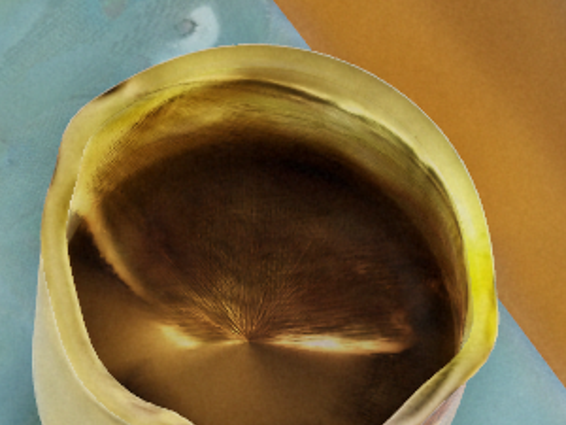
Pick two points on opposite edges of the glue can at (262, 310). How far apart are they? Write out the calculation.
Real size ≈ 6.7 cm
Edges: (35, 310), (498, 310)
Apparent size = 498 − 35 = 463 px
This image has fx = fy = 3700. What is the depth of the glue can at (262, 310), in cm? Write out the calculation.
Distance from the camera = focal length × real size ÷ apparent size = 3700 × 6.7 ÷ 463 = 53.5 cm
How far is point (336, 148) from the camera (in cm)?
57.2
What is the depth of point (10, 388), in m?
0.604
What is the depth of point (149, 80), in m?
0.543
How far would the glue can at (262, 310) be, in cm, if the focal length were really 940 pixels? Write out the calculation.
Distance from the camera = focal length × real size ÷ apparent size = 940 × 6.7 ÷ 463 = 13.6 cm
